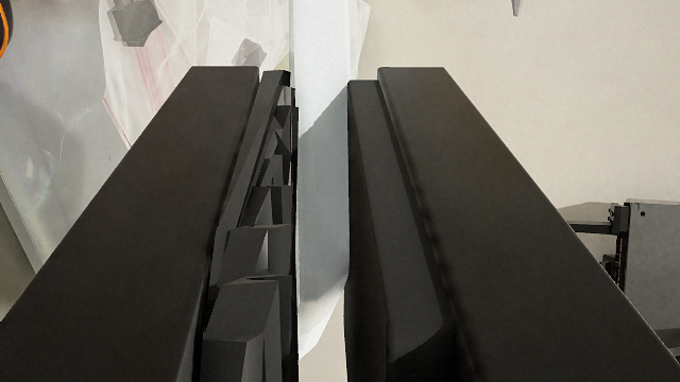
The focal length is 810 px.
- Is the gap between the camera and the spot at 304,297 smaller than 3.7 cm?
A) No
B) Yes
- A) No
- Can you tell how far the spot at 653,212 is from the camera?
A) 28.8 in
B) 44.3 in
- A) 28.8 in
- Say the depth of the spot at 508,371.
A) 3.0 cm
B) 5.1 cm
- A) 3.0 cm
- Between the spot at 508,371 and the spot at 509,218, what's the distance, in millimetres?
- 15 mm
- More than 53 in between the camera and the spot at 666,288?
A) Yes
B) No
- B) No
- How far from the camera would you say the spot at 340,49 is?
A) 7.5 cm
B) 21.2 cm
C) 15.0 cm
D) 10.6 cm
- A) 7.5 cm
